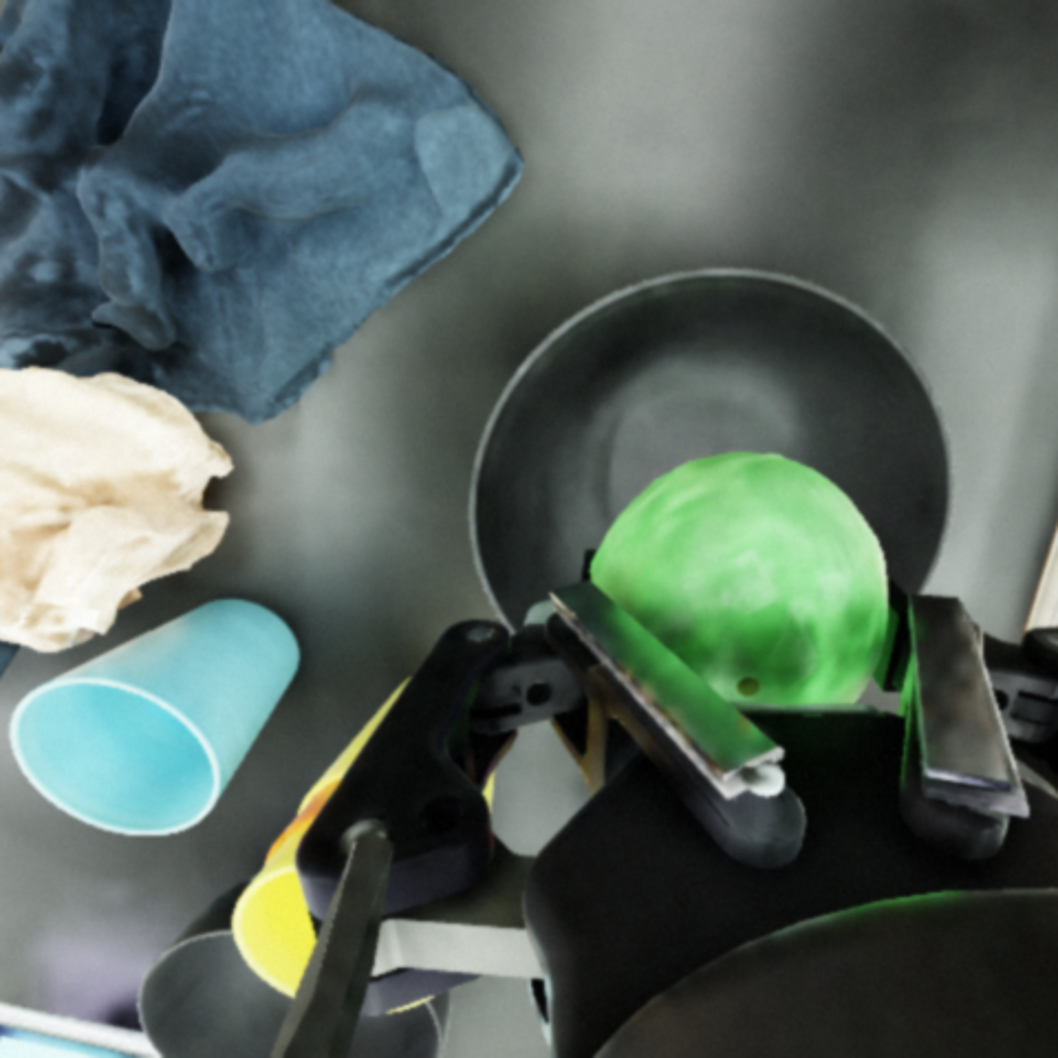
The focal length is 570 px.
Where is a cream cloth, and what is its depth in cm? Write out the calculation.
Location: (40, 534)
Endpoints: (34, 647), (76, 377)
Span in the image = sqrt((76 - 34)^2 + (647 - 377)^2) = 273 px
Actual span: about 10.9 cm
Distance = focal length * actual span / span in the image = 570 * 10.9 / 273 = 22.8 cm
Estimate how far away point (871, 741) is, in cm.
9.1
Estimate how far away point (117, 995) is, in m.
0.41
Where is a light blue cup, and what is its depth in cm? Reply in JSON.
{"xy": [131, 724], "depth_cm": 25.9}
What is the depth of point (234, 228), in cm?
21.6
